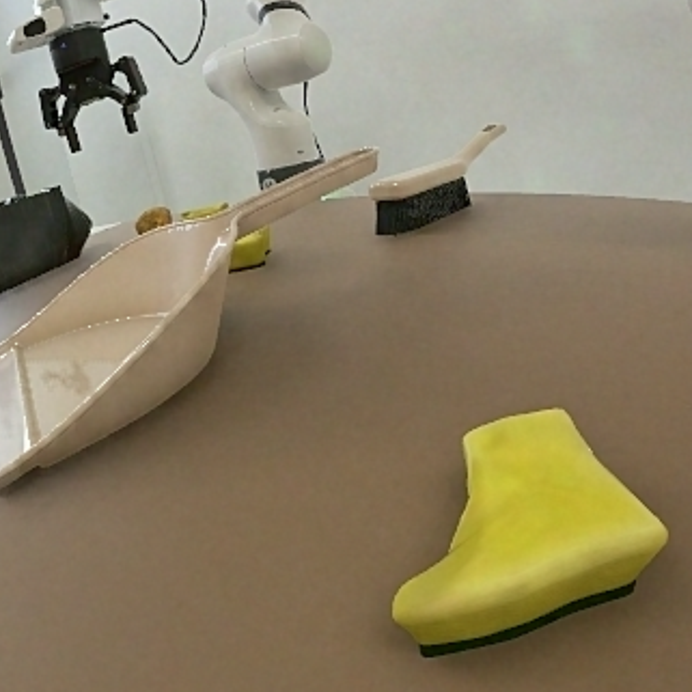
**What distance separates the bin @ 16,244 from the camera?**
0.688m

**What depth does the camera see the dustpan @ 95,367 at?**
0.316m

**depth check: the surface at 557,333 vs the brush @ 408,208, which is farther**
the brush @ 408,208

**depth of the surface at 171,268**
0.382m

**Of the yellow block @ 578,555 and the surface at 455,382, which sits deeper in the scene?**
the surface at 455,382

